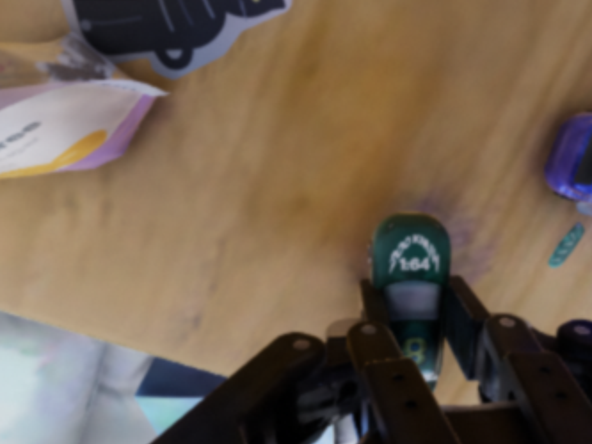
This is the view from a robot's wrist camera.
| camera distance the point at <221, 308> minus the point at <335, 366> | 7.8cm |
| the point at <360, 144> z distance from camera | 17.6cm |
| the point at <425, 231> z distance from camera | 14.8cm |
